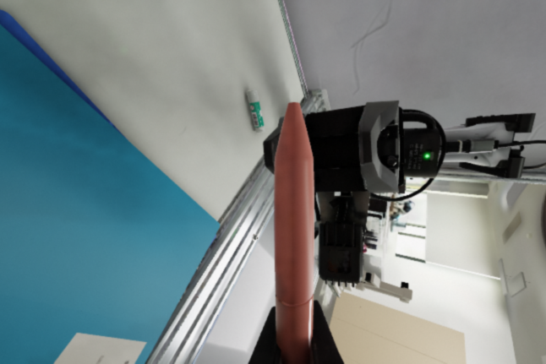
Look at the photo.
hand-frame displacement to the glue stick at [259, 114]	left by 6.5 cm / up by 5.2 cm / forward by 37.1 cm
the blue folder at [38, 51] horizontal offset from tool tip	left by 21.3 cm
